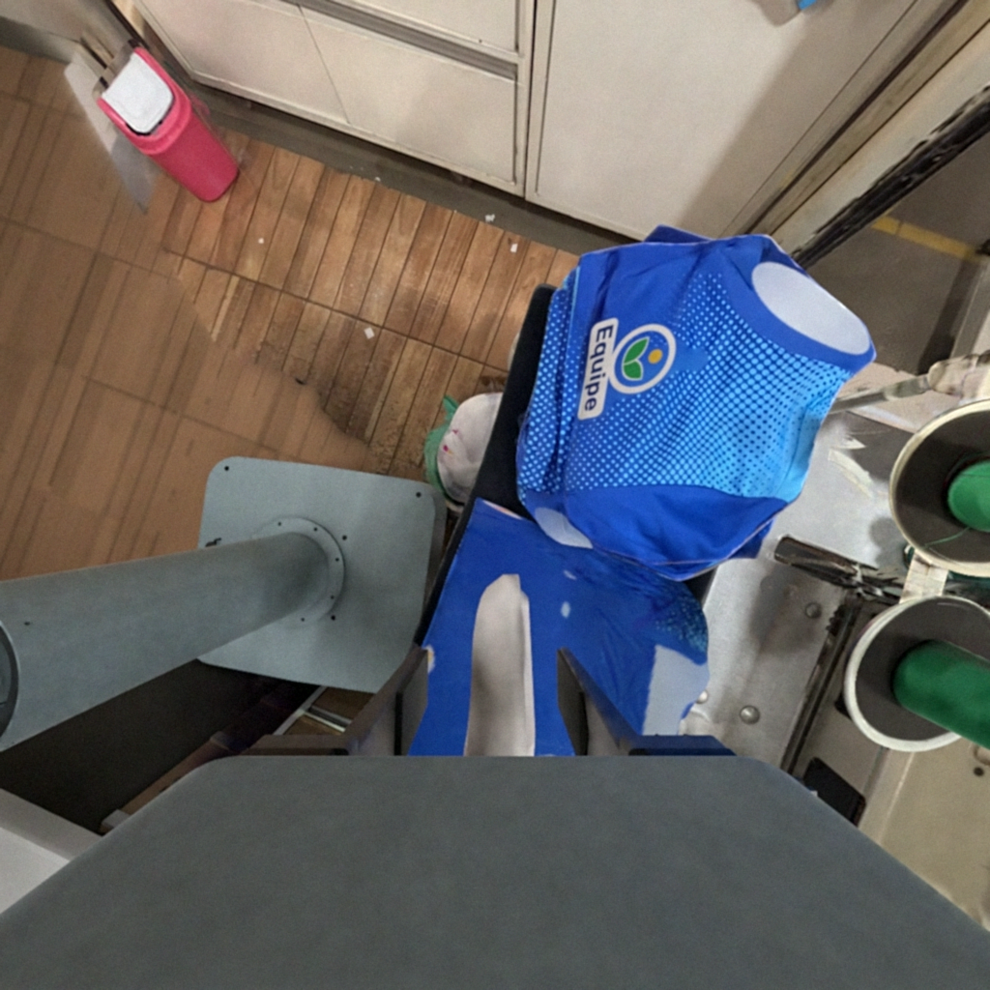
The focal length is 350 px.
Query: To get my fingers lined up with the folded jersey seen at column 533, row 438, which way and how far do I move sideways?
Result: 1.5 in right.
Query: Relative to where the hand is now, is the green thread cone seen at column 952, row 673 left or right?
Result: Right.
Query: In the left-right direction, how far is the cream thread stand seen at column 932, row 534 from the fingers?
Result: 12.0 in right.
